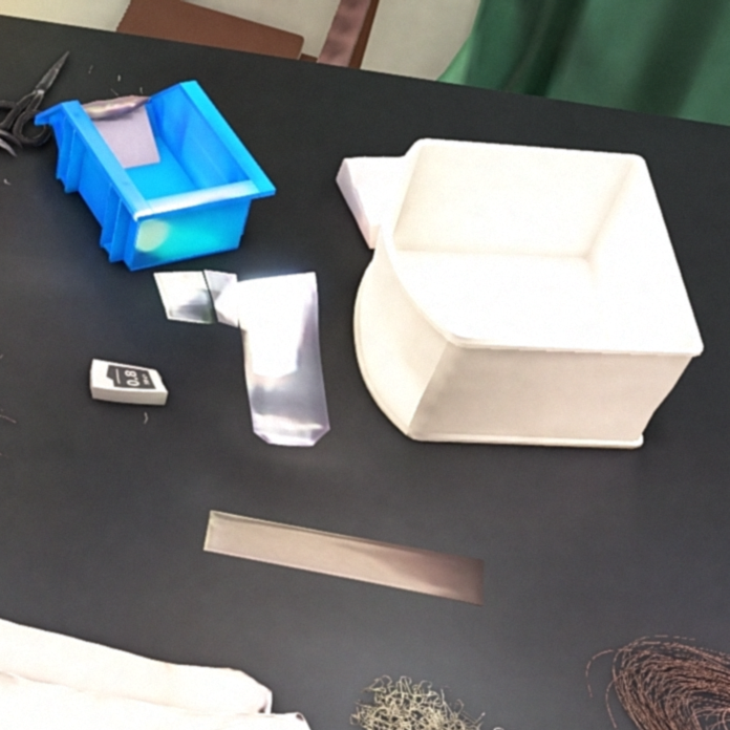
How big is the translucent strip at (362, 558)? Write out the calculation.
Physical size: about 20.5 cm
Edges: (207, 527), (483, 583)
Apparent size = sqrt((483 - 207)^2 + (583 - 527)^2) = 282 px
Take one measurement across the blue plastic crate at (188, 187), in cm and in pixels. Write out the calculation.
Physical size: about 13.6 cm
Edges: (91, 210), (227, 123)
Apparent size = sqrt((227 - 91)^2 + (210 - 123)^2) = 161 px
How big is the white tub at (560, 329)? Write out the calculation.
Physical size: about 26.0 cm
Edges: (359, 285), (690, 307)
Apparent size = sqrt((690 - 359)^2 + (307 - 285)^2) = 332 px
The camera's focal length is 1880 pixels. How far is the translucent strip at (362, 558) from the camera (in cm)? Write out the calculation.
Depth = focal length * physical size / apparent size = 1880 * 20.5 / 282 = 136.7 cm
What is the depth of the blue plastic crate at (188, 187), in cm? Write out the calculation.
Depth = focal length * physical size / apparent size = 1880 * 13.6 / 161 = 158.8 cm
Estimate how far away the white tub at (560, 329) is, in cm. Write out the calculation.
Depth = focal length * physical size / apparent size = 1880 * 26.0 / 332 = 147.2 cm
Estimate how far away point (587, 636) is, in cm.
135.4
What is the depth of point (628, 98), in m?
2.63
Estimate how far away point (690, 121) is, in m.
1.83
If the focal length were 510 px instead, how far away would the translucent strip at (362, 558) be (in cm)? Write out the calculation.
Depth = focal length * physical size / apparent size = 510 * 20.5 / 282 = 37.1 cm
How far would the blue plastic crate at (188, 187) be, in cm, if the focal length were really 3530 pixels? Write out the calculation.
Depth = focal length * physical size / apparent size = 3530 * 13.6 / 161 = 298.2 cm
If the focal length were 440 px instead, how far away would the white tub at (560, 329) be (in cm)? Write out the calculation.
Depth = focal length * physical size / apparent size = 440 * 26.0 / 332 = 34.5 cm
